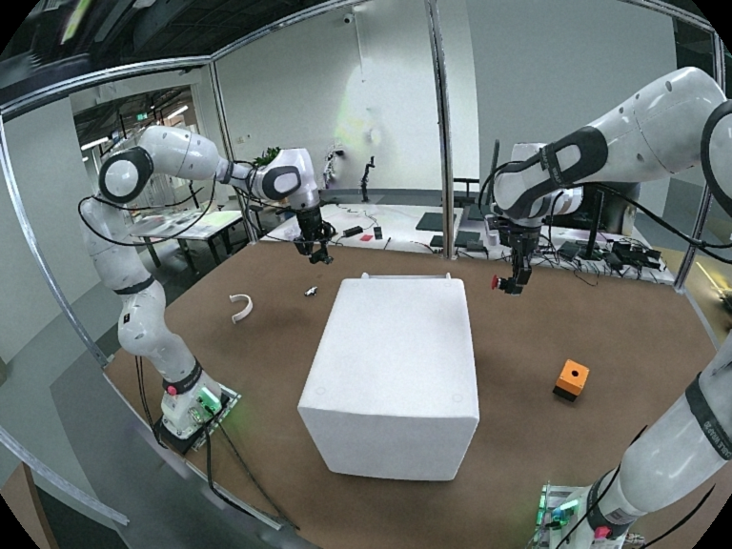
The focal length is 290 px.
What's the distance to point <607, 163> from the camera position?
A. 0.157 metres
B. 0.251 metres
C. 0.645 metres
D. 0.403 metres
B
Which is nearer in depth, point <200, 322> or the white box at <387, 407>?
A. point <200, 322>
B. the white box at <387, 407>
B
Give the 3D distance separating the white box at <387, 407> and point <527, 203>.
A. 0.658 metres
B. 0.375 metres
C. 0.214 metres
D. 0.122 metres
B
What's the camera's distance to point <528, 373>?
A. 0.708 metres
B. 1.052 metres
A
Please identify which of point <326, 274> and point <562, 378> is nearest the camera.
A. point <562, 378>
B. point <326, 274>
A
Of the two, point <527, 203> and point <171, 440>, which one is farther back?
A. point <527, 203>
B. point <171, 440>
B
